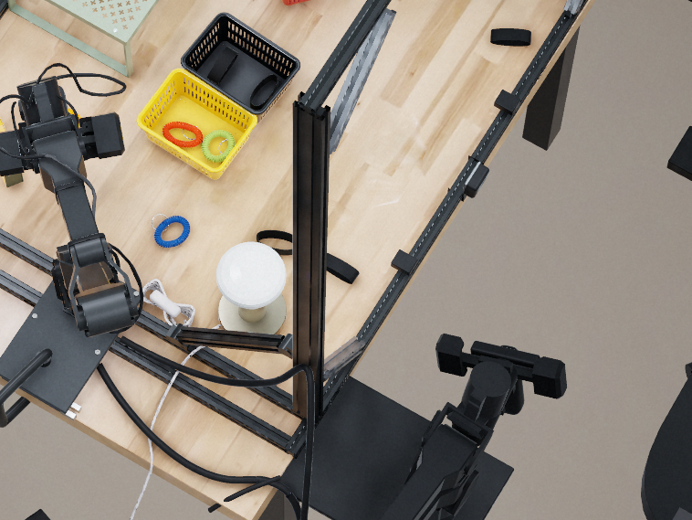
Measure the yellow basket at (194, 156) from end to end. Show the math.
Physical span ≈ 15.5 cm
Edges: (153, 96), (239, 151)
Apparent span = sqrt((239 - 153)^2 + (151 - 96)^2) = 102 px
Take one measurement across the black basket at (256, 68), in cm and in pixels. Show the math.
Physical span ≈ 15.7 cm
Edges: (200, 33), (282, 95)
Apparent span = sqrt((282 - 200)^2 + (95 - 33)^2) = 103 px
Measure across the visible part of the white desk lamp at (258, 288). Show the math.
Physical span ≈ 9.1 cm
Edges: (219, 288), (283, 288)
Apparent span = 283 - 219 = 64 px
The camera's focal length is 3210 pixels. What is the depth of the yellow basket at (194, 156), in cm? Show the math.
Depth = focal length * physical span / apparent span = 3210 * 15.5 / 102 = 487.8 cm
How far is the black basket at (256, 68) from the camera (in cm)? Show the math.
Depth = focal length * physical span / apparent span = 3210 * 15.7 / 103 = 489.3 cm
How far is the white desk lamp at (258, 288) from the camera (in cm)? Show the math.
Depth = focal length * physical span / apparent span = 3210 * 9.1 / 64 = 456.4 cm
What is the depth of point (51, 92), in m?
4.453
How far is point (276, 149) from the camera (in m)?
4.773
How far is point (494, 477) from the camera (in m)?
4.595
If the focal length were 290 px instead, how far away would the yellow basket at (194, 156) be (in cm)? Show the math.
Depth = focal length * physical span / apparent span = 290 * 15.5 / 102 = 44.1 cm
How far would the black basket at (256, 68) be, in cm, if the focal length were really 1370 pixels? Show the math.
Depth = focal length * physical span / apparent span = 1370 * 15.7 / 103 = 208.8 cm
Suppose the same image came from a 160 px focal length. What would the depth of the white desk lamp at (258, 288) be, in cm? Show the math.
Depth = focal length * physical span / apparent span = 160 * 9.1 / 64 = 22.8 cm
